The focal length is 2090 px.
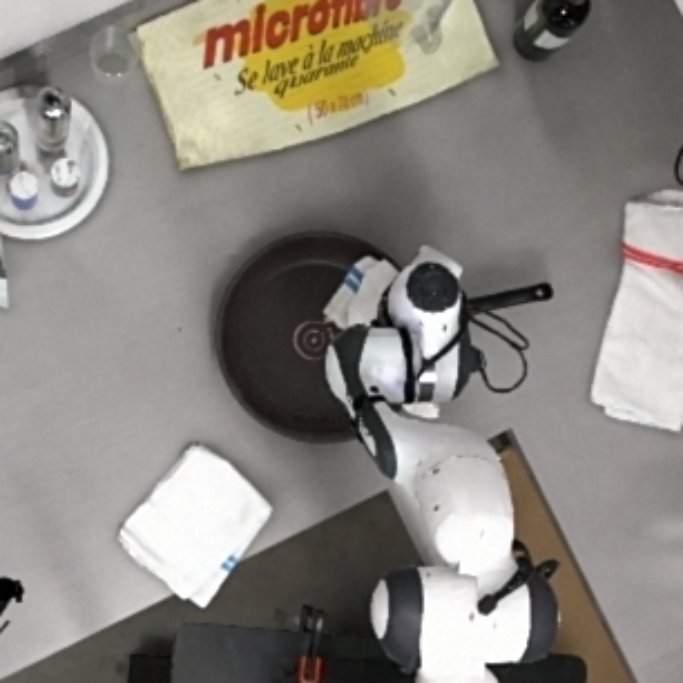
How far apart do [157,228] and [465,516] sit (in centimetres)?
90.0

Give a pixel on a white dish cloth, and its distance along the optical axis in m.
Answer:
(164, 530), 3.034 m

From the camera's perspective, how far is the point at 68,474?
9.983ft

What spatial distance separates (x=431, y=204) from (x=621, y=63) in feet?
1.22

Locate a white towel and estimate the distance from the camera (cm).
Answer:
[652,331], 318.5 cm

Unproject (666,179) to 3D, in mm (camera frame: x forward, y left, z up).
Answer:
(3230, -495, 247)

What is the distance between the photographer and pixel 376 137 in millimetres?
3172

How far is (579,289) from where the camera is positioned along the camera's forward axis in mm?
3189

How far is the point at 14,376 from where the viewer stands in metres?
3.05

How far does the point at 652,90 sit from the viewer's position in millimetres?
3244

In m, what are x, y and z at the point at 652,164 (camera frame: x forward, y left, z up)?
(3.230, -0.475, 0.271)

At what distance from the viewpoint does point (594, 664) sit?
3329 mm

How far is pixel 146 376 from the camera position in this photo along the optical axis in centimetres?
307.7

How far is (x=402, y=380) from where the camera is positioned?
8.718ft

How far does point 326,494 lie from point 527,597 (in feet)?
2.38

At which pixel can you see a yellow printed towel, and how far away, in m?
(286, 88), 3.154 m

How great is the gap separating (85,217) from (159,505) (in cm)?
44.1
